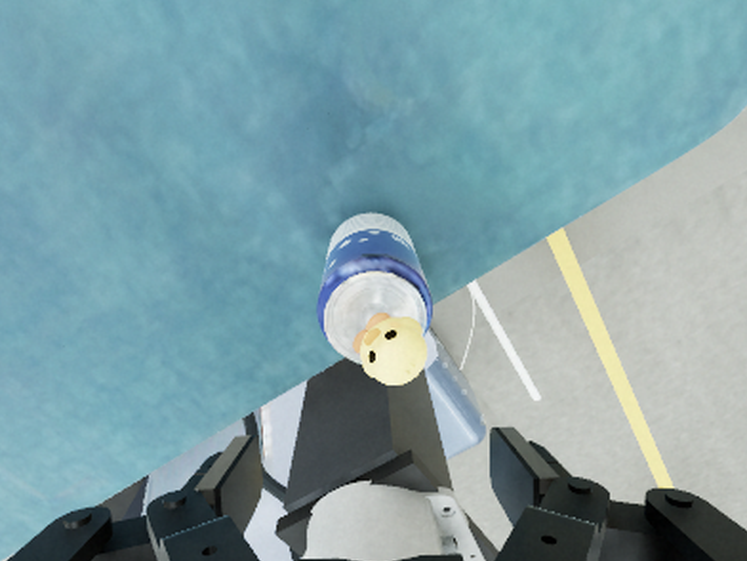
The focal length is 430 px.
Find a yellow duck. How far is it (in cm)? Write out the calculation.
Position in the image: (383, 338)
Edge pixels: (366, 373), (418, 322)
Span in pixels = sqrt((418 - 366)^2 + (373 - 322)^2) = 73 px
Real span ≈ 3.7 cm
Depth = focal length * real span / span in pixels = 430 * 3.7 / 73 = 21.8 cm
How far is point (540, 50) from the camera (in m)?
0.277
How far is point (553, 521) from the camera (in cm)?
7.8
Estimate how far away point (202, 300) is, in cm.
35.0
